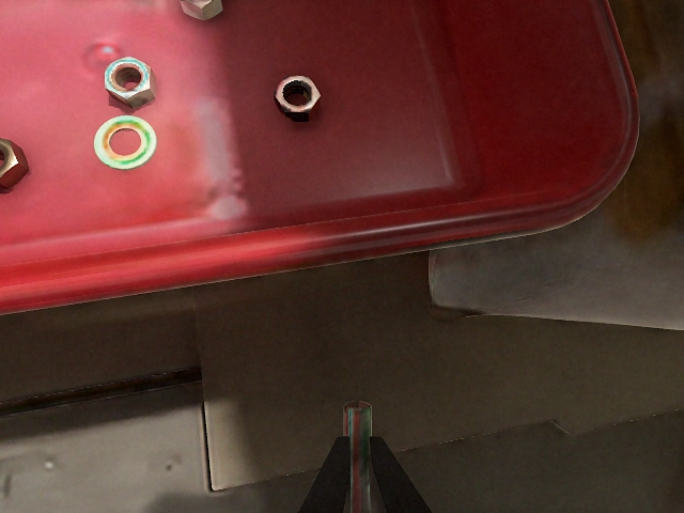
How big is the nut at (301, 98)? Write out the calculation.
Physical size ≈ 1.3 cm
Edges: (273, 98), (320, 98)
Size in the image = 320 − 273 = 47 px
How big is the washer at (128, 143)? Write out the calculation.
Physical size ≈ 1.6 cm
Edges: (94, 143), (157, 143)
Size in the image = 157 − 94 = 63 px
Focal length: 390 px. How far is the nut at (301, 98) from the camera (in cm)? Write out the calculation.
Depth = focal length × physical size / size in the image = 390 × 1.3 / 47 = 10.8 cm
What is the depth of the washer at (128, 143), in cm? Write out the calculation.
Depth = focal length × physical size / size in the image = 390 × 1.6 / 63 = 9.9 cm
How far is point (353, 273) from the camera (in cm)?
21.2
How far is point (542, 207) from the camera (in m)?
0.07
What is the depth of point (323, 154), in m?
0.12
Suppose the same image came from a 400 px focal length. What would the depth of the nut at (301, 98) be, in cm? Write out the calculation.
Depth = focal length × physical size / size in the image = 400 × 1.3 / 47 = 11.1 cm
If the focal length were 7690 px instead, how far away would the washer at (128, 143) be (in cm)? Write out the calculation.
Depth = focal length × physical size / size in the image = 7690 × 1.6 / 63 = 195.3 cm
